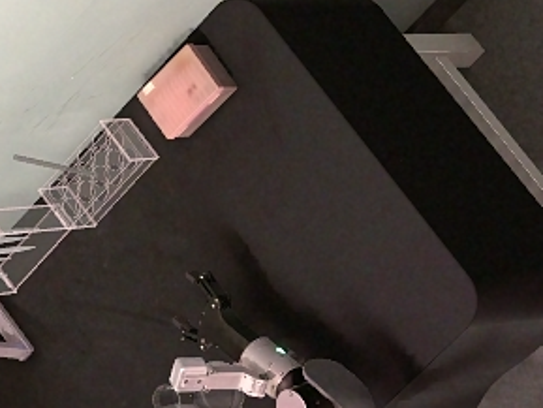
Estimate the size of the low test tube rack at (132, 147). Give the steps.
True size ≈ 17.3 cm
Edge pixels: (58, 216), (138, 129)
Size in the image = sqrt((138 - 58)^2 + (216 - 129)^2) = 118 px
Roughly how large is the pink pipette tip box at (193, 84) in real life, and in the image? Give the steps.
True size ≈ 12.6 cm
Edge pixels: (156, 122), (217, 60)
Size in the image = sqrt((217 - 156)^2 + (122 - 60)^2) = 87 px
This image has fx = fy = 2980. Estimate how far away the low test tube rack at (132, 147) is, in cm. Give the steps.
Depth = focal length * true size / size in the image = 2980 * 17.3 / 118 = 436.9 cm
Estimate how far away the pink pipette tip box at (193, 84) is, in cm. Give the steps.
Depth = focal length * true size / size in the image = 2980 * 12.6 / 87 = 431.6 cm
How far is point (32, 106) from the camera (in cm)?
418.5
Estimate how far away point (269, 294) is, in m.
4.251
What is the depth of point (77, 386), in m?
4.450
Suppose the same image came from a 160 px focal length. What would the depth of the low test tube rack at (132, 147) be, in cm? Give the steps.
Depth = focal length * true size / size in the image = 160 * 17.3 / 118 = 23.5 cm
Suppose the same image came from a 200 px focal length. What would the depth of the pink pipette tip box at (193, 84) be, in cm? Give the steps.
Depth = focal length * true size / size in the image = 200 * 12.6 / 87 = 29.0 cm
